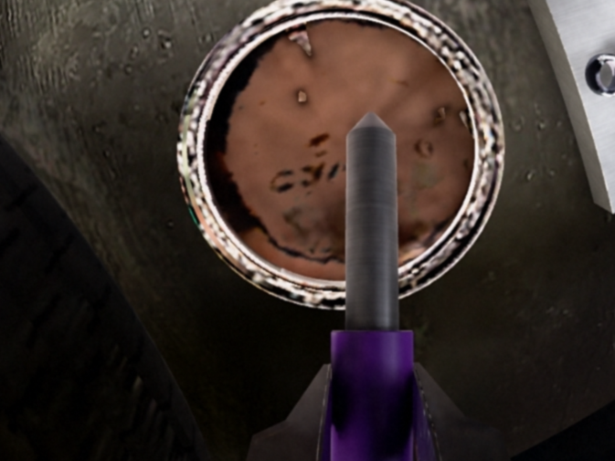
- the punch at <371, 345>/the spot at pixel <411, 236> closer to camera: punch at <371, 345>
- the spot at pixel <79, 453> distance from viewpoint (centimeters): 14.5
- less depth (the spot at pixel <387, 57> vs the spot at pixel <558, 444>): spot at pixel <387, 57>
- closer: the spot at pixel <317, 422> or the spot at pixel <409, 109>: spot at pixel <317, 422>
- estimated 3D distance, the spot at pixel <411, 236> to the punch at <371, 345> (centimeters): 7.0
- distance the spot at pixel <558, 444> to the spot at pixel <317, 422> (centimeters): 18.8
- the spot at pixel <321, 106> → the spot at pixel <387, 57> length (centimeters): 2.6
